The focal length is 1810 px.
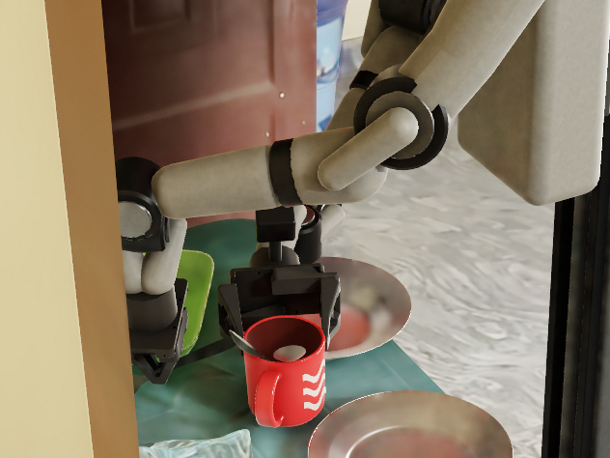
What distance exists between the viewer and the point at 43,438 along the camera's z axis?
1.42 m

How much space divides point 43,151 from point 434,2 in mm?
889

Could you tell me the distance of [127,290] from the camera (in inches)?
71.52

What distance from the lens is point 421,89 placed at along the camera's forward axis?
1635 mm

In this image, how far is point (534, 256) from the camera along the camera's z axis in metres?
3.46

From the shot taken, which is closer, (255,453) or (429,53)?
(429,53)

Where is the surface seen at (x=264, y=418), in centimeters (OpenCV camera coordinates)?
(-4.1, 19.3, 184.4)

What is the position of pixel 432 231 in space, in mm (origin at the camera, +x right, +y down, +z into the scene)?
(250, 5, 3542)

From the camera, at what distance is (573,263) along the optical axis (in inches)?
81.29

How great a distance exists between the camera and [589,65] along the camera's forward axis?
182.6 centimetres

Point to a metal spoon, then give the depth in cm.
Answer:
(280, 355), 182.6 cm

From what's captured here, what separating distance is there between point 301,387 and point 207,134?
837mm

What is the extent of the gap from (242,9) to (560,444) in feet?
2.58

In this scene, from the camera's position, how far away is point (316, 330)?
1.90 metres

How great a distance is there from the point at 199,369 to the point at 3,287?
0.69 metres

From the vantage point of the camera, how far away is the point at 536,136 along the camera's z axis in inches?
72.77

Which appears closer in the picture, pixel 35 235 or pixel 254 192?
pixel 35 235
